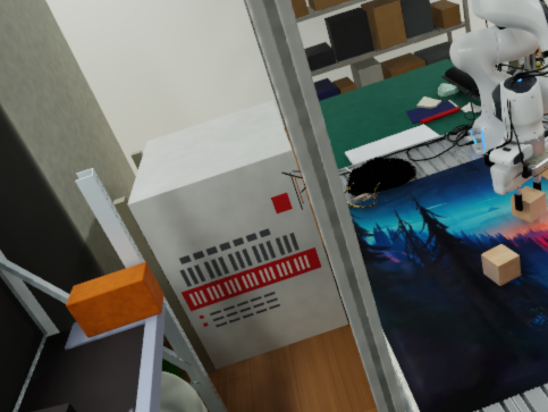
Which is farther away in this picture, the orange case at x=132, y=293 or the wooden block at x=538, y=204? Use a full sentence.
Of the orange case at x=132, y=293 and the wooden block at x=538, y=204, the more distant from the viewpoint is the orange case.
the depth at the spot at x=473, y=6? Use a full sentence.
From the look of it, the spot at x=473, y=6 is 1.39 meters from the camera.
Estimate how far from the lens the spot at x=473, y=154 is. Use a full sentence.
Relative to the camera, the spot at x=473, y=154 sits at a depth of 1.64 meters.
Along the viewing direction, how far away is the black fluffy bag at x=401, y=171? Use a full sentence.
The camera is separated from the black fluffy bag at x=401, y=171 by 1.59 meters.
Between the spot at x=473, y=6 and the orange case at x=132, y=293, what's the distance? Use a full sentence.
The orange case at x=132, y=293 lies at a distance from the spot at x=473, y=6 of about 1.27 meters.
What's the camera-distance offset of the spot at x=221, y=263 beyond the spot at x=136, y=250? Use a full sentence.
Compared with the spot at x=136, y=250, the spot at x=221, y=263 is farther from the lens by 0.47 meters.
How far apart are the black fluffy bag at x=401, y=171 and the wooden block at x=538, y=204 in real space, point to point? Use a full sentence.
The black fluffy bag at x=401, y=171 and the wooden block at x=538, y=204 sit about 0.47 meters from each other.
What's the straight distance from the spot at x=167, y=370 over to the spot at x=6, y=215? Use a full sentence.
The direct distance between the spot at x=167, y=370 and the spot at x=6, y=215 works out to 0.78 meters.
